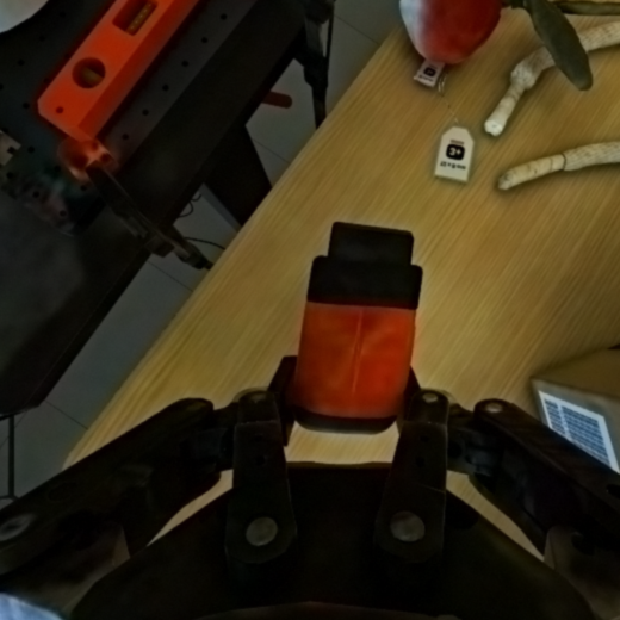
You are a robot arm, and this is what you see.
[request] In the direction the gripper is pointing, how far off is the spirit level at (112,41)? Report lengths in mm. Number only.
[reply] 151
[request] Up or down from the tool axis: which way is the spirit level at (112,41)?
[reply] up
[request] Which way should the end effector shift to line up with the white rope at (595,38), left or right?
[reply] right
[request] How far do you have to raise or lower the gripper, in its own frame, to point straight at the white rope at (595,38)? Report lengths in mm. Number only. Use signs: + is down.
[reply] -227
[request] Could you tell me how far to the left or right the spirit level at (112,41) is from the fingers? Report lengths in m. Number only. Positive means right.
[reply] -0.170
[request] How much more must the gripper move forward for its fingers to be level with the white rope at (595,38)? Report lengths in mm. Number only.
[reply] 236
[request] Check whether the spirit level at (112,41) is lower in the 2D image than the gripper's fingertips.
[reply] no
